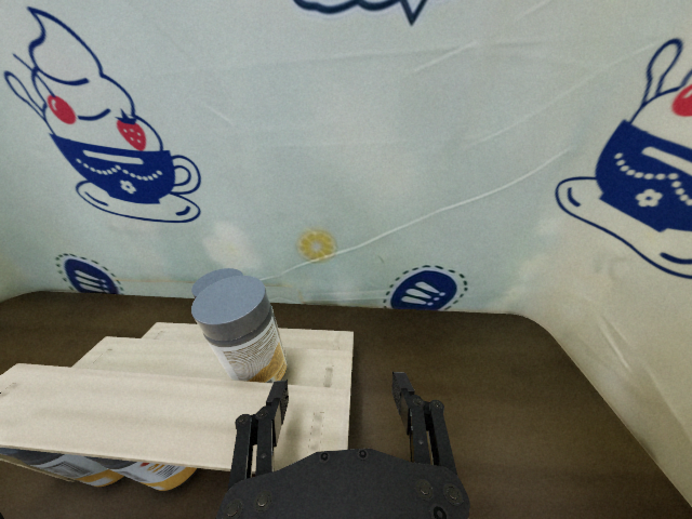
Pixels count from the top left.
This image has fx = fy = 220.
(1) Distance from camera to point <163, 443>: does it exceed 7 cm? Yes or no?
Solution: Yes.
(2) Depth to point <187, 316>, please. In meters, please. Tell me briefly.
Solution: The estimated depth of point <187, 316> from the camera is 0.393 m.
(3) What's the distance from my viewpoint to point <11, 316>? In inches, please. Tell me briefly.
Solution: From the viewpoint of this photo, point <11, 316> is 15.5 in away.
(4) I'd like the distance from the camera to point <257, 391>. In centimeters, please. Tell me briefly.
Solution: In camera coordinates, point <257, 391> has a depth of 17.6 cm.
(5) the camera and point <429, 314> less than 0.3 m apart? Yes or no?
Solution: No.
